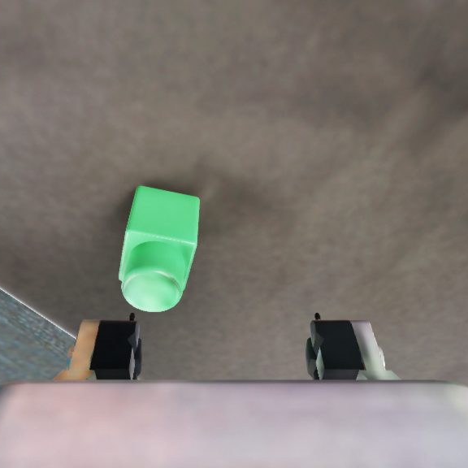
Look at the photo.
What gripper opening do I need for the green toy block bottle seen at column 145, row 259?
The green toy block bottle seen at column 145, row 259 is approximately 3.1 cm in width.
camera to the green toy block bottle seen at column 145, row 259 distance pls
The green toy block bottle seen at column 145, row 259 has a depth from the camera of 19.9 cm.
